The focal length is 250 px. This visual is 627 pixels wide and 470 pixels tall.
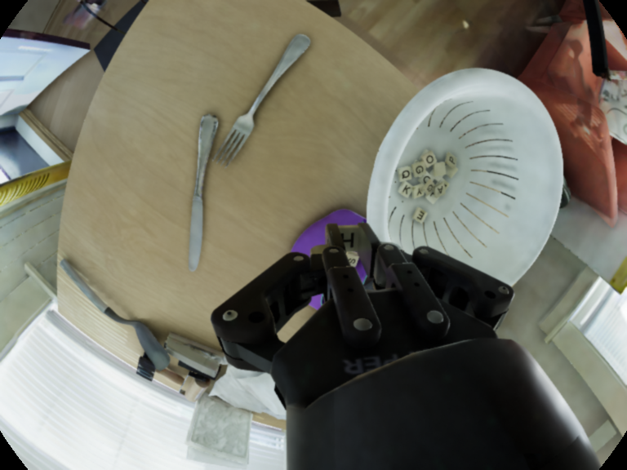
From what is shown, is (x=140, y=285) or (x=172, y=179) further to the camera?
(x=140, y=285)

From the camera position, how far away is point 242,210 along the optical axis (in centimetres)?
36.3

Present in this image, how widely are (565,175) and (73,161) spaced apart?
1.865 meters

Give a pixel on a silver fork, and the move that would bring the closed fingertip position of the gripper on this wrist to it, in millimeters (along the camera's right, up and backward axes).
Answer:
(245, 124), offset (-113, 148, -134)

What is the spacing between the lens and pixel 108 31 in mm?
688

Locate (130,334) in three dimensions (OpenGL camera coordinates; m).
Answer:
(-0.440, -0.238, -0.469)

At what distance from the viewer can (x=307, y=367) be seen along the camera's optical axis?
0.068 meters

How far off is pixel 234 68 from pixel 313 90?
11.1 cm

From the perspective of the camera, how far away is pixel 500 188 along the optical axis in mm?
299

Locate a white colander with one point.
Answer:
(526,228)

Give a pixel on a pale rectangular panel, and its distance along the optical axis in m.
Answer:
(195, 454), 0.414 m

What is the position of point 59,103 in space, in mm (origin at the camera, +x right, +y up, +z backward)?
(-1462, 758, -789)

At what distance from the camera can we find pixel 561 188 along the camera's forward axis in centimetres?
19.7

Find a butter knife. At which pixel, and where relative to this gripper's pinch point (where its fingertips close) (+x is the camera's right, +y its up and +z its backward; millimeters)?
(206, 128), offset (-166, 145, -128)

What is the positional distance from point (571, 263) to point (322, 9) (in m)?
1.631

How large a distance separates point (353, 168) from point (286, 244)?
152 mm

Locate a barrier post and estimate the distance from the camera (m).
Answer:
(33,180), 0.426 m

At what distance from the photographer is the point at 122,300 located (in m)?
0.426

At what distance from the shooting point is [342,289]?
0.092 meters

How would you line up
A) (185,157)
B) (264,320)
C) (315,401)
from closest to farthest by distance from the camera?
(315,401) < (264,320) < (185,157)

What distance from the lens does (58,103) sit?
78.7cm
